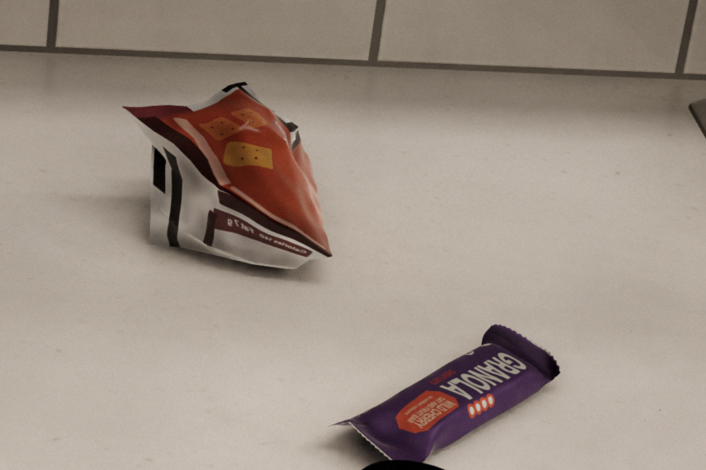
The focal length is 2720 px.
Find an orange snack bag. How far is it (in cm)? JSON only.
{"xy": [232, 203], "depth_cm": 141.2}
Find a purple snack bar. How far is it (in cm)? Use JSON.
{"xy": [397, 432], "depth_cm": 130.0}
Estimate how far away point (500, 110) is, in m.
1.670
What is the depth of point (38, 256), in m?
1.435
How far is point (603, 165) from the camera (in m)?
1.618
